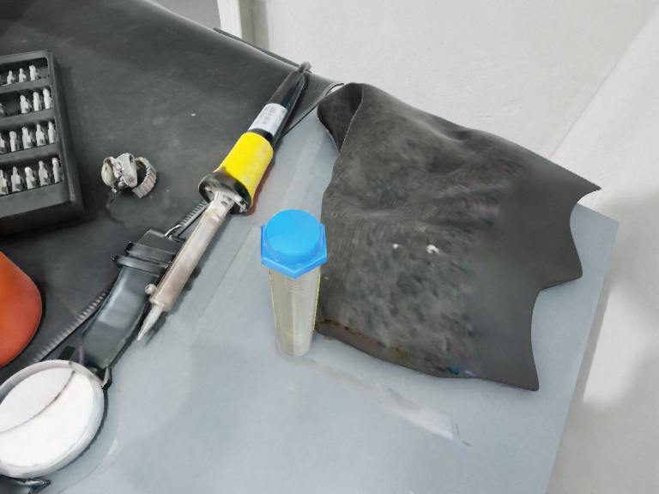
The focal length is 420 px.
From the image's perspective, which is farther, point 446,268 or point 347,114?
point 347,114

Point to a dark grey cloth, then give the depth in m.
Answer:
(449, 231), 0.213 m

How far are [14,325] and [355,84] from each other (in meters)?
0.235

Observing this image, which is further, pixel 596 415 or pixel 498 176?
pixel 498 176

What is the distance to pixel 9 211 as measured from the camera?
23.1 centimetres

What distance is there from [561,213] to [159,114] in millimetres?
272

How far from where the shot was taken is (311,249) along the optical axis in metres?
0.132

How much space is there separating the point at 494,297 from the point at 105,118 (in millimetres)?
278

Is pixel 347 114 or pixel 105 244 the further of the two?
pixel 347 114

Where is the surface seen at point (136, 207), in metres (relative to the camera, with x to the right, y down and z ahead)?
(-0.118, -0.024, 0.256)

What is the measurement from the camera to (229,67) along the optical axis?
33.5 cm

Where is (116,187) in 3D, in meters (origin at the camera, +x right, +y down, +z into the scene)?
(-0.125, -0.035, 0.248)

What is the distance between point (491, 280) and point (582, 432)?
0.276ft

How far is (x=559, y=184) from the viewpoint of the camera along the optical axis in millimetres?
254

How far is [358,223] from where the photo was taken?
0.706ft

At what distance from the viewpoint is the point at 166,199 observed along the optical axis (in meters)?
0.261

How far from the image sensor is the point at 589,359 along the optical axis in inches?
9.21

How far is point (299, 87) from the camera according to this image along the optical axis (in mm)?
300
